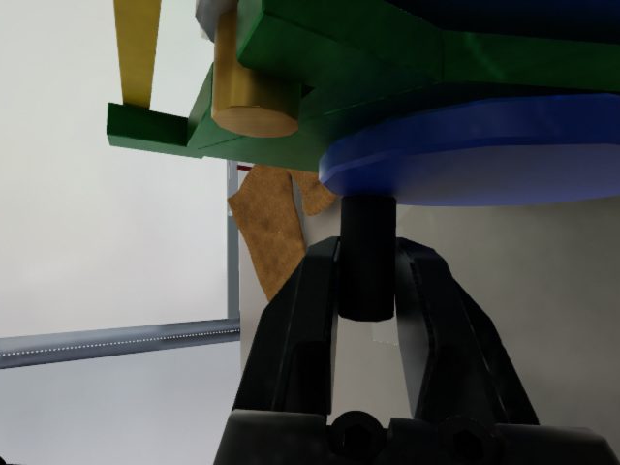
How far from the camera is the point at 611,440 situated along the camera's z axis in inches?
4.71

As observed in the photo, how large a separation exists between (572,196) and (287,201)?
0.290m

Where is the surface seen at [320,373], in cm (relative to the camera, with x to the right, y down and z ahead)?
(0.2, 2.7, 6.5)

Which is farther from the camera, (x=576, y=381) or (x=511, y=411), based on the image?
(x=576, y=381)

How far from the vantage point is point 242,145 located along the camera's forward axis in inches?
3.48

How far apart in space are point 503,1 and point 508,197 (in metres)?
0.056

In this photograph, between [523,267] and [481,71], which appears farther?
[523,267]

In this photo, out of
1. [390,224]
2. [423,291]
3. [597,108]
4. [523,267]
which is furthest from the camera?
[523,267]

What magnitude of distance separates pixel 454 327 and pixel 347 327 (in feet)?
0.761

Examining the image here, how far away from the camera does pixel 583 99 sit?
0.143ft

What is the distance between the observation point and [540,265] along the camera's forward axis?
0.145 m

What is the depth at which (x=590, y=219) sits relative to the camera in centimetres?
12.9

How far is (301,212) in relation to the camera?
373 millimetres

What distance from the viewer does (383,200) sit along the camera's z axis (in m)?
0.092

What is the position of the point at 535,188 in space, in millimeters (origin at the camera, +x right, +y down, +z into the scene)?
(54, -11, 78)

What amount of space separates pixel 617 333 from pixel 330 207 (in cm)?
22.7

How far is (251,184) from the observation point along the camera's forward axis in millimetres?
378

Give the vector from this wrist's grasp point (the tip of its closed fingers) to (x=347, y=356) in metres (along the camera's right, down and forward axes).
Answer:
(0.013, 0.101, 0.171)

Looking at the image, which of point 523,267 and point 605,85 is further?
point 523,267

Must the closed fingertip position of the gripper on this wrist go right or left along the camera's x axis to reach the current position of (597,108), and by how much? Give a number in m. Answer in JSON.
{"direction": "right", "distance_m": 0.020}

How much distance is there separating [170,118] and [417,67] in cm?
6.8

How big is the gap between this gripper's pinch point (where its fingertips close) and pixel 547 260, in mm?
93

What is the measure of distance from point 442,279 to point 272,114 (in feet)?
0.158

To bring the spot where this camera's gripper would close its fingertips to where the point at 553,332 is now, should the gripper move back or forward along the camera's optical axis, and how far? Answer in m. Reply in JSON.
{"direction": "forward", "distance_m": 0.029}

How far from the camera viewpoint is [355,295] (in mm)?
91

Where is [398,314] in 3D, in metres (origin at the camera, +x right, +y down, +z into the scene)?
(0.025, 0.023, 0.092)

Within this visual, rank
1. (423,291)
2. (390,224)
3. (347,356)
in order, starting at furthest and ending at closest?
(347,356)
(390,224)
(423,291)
